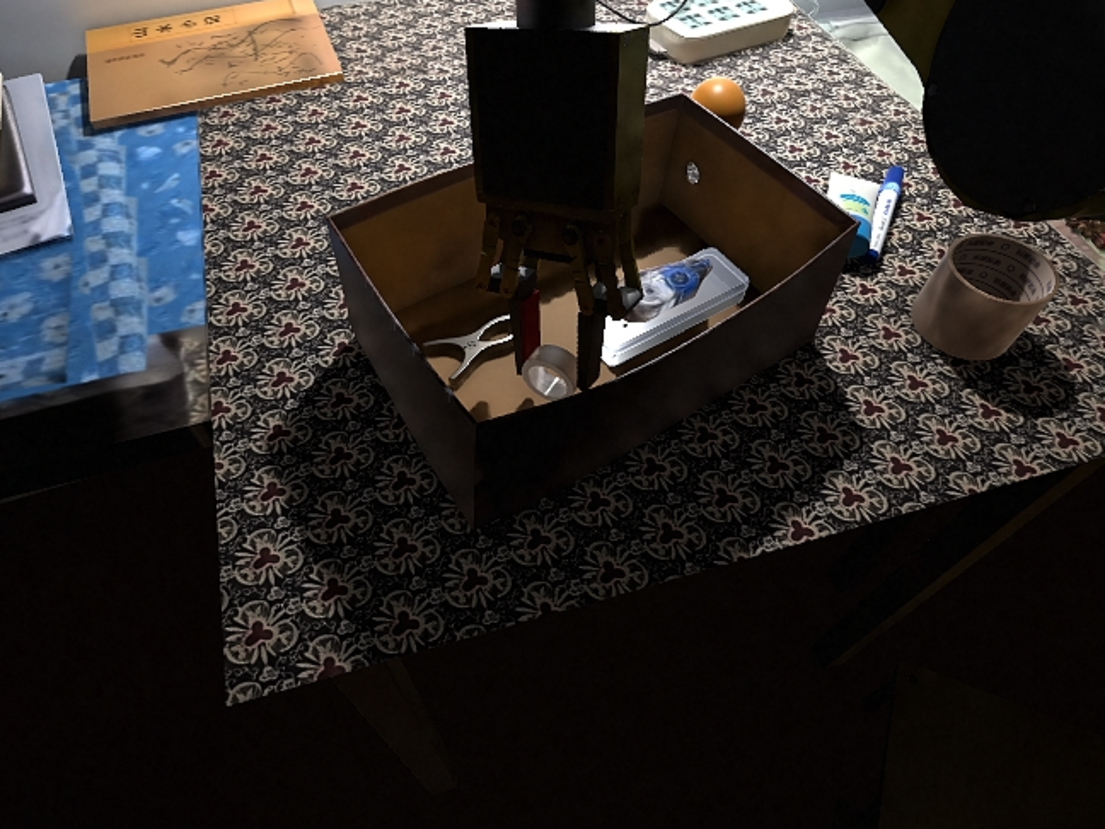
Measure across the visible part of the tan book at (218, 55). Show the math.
Real size ~ 24.8 cm
Edge pixels: (88, 80), (327, 35)
Apparent size = sqrt((327 - 88)**2 + (80 - 35)**2) = 243 px
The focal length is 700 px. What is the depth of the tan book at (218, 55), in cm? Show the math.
Distance from the camera = focal length * real size / apparent size = 700 * 24.8 / 243 = 71.4 cm
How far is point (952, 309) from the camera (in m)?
0.531
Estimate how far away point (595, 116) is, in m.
0.368
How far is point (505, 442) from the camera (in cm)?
39.6
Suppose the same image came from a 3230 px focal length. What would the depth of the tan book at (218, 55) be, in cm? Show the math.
Distance from the camera = focal length * real size / apparent size = 3230 * 24.8 / 243 = 329.6 cm
